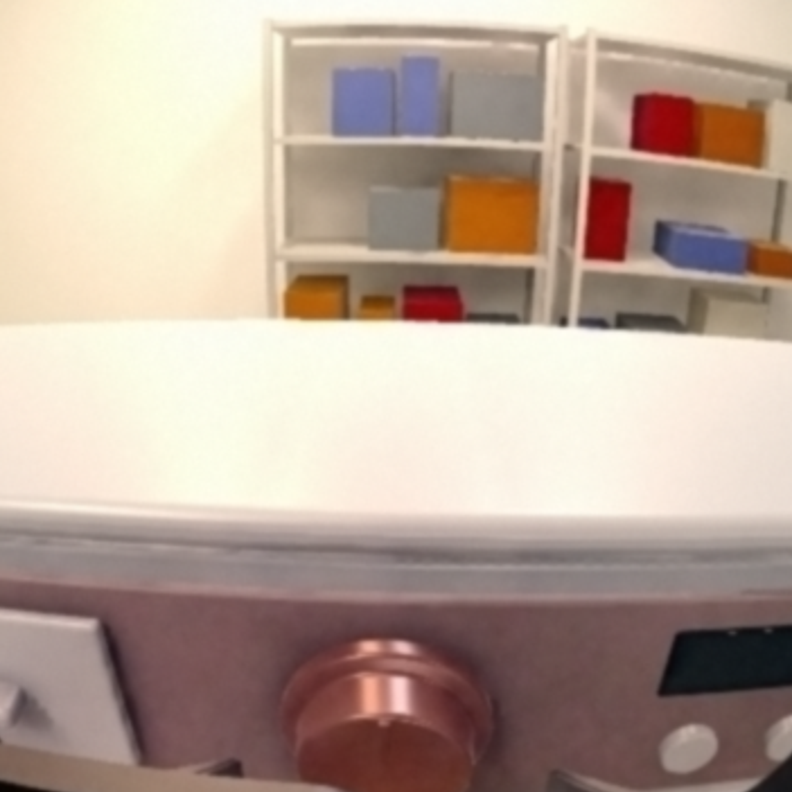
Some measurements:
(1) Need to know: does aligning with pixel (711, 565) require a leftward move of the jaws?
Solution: no
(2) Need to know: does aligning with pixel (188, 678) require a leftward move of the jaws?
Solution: yes
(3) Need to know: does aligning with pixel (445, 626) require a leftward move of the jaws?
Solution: no
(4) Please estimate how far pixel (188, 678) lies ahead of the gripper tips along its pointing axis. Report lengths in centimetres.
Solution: 1.7 cm
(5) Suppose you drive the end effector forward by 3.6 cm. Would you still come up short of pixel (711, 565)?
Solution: no
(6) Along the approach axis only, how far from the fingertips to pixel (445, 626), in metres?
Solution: 0.017 m
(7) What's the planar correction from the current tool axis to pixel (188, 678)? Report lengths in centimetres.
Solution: left: 4.9 cm, up: 1.4 cm
